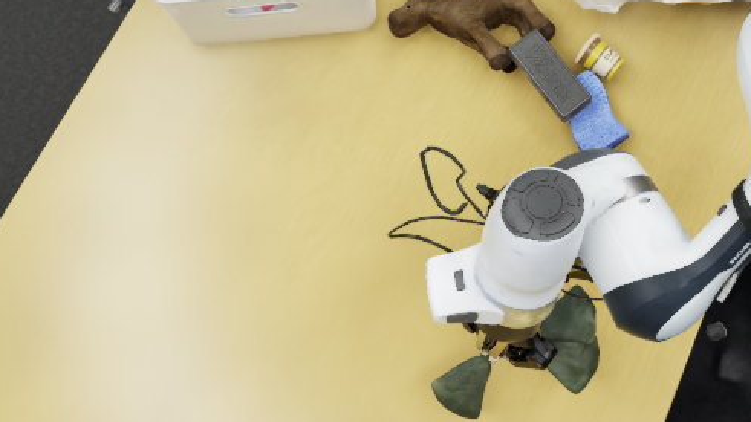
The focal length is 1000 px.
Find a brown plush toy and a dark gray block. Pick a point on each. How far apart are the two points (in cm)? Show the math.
Brown plush toy: pixel (519, 11), depth ~ 139.0 cm
Dark gray block: pixel (537, 57), depth ~ 135.1 cm
Gap in the image plane ~ 7.0 cm
Depth gap = 139.0 - 135.1 = 3.9 cm
Total distance = sqrt(gap in the image plane**2 + depth gap**2) = sqrt(7.0**2 + 3.9**2) = 8.0 cm
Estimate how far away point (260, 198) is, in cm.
136.3
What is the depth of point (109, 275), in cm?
133.8
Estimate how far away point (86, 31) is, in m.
2.614
